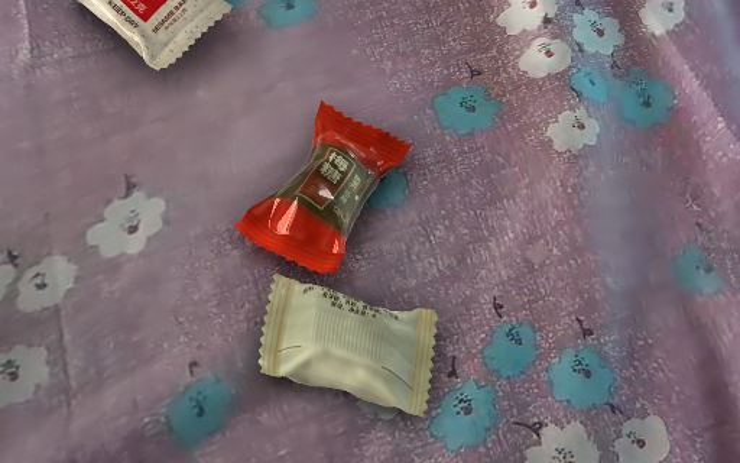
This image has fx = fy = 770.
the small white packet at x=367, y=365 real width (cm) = 2.9
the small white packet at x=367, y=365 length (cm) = 5.5
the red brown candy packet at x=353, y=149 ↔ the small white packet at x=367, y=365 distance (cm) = 7.6
